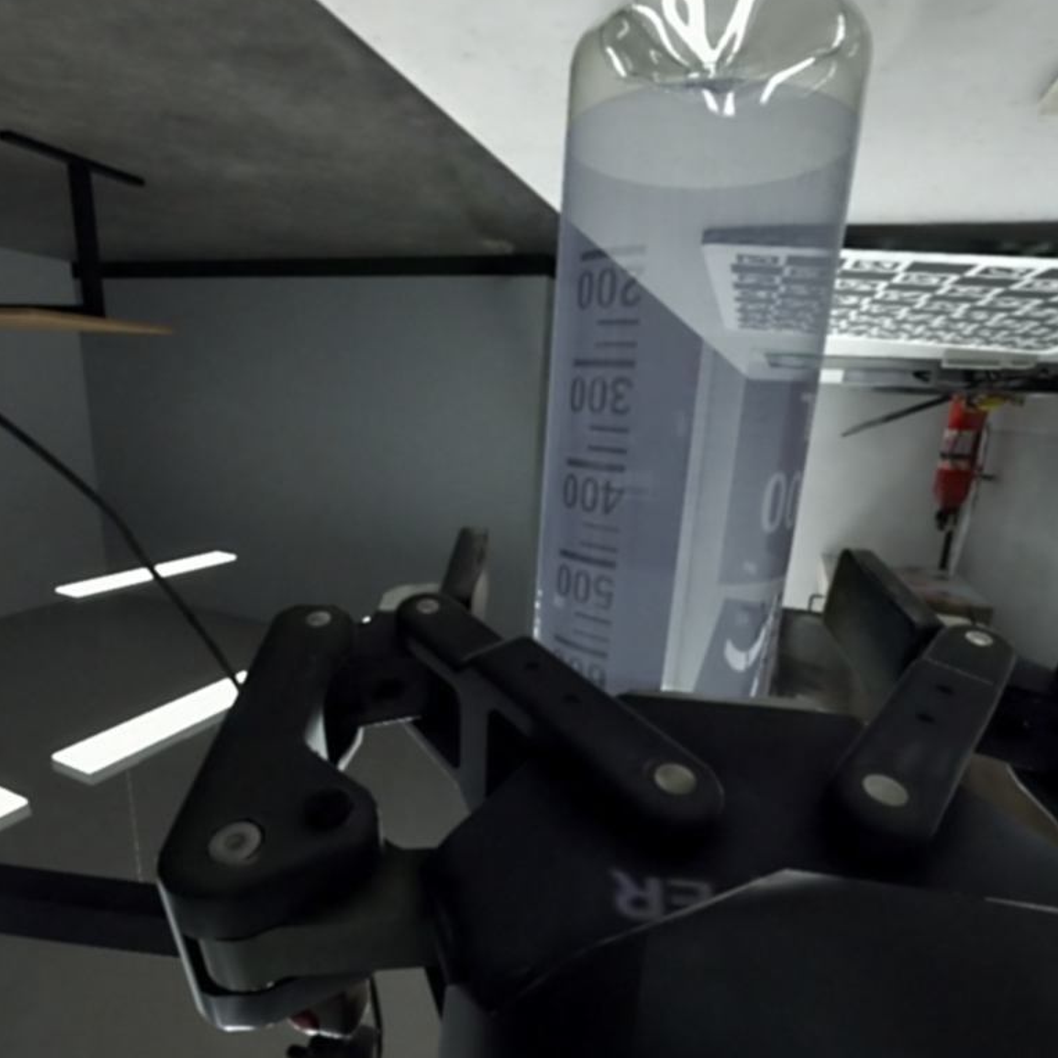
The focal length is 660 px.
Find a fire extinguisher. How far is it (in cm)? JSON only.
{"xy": [954, 449], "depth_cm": 165.2}
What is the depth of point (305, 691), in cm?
9.7
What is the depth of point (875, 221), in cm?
31.6
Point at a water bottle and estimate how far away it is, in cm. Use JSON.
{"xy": [699, 129], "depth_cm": 14.0}
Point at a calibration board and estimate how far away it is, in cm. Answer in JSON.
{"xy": [882, 304], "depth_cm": 46.4}
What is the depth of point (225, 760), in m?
0.084
